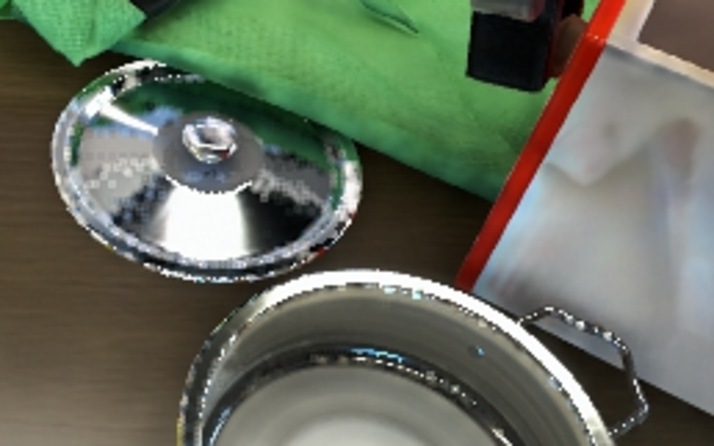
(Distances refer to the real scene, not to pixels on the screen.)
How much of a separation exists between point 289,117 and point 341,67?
0.027 metres

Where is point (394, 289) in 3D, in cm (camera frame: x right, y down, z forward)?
(0.8, 1.7, 25.7)

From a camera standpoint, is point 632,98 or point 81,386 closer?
point 632,98

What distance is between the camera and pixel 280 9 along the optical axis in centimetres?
35.6

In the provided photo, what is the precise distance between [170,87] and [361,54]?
7.0 cm

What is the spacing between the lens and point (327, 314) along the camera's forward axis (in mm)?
260

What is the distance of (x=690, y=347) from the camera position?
26.7 centimetres

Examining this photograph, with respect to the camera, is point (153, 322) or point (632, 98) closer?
point (632, 98)

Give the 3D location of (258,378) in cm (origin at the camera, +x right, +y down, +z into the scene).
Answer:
(-2.6, 4.1, 26.3)

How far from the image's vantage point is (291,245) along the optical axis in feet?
0.973

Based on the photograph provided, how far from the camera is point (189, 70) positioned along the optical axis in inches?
12.87

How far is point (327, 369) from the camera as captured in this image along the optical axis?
0.271 meters

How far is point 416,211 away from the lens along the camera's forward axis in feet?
1.049

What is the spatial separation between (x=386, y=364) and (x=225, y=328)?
58 millimetres

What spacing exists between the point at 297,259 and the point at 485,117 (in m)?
0.099

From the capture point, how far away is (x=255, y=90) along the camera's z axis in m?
0.324
